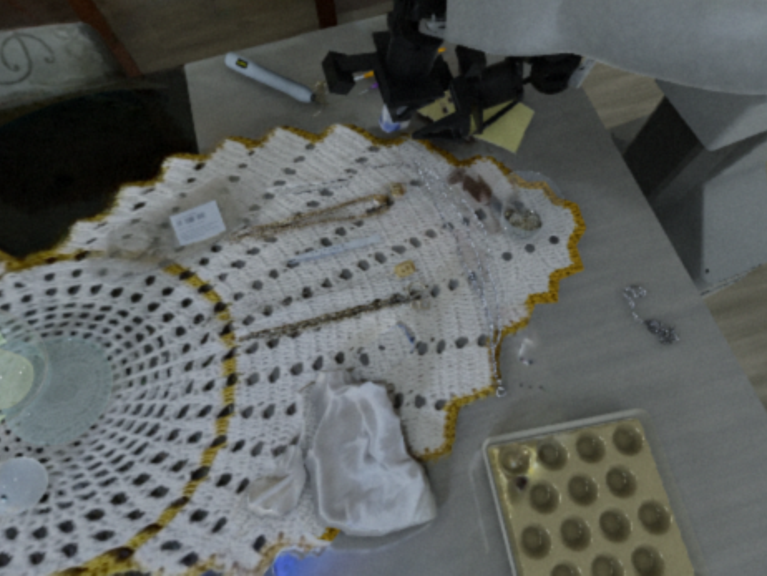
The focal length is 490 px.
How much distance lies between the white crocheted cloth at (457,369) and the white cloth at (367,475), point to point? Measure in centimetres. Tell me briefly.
~17.6 centimetres
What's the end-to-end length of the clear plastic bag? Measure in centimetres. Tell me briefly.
About 27.7 centimetres, I think.
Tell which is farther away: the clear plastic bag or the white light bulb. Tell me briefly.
My answer is the clear plastic bag.
